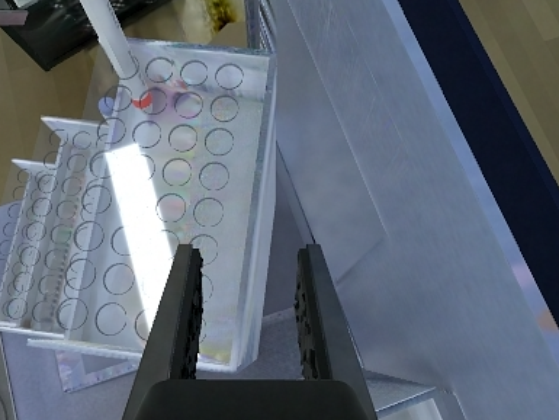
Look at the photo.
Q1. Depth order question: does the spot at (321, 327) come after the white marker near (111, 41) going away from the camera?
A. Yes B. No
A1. B.

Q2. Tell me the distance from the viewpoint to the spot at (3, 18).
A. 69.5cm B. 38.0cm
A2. A.

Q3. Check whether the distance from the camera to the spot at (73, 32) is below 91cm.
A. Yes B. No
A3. B.

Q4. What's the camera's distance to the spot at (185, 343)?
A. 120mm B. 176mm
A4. A.

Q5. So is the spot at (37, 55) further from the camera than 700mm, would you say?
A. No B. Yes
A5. B.

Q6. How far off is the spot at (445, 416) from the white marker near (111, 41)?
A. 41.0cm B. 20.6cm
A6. B.

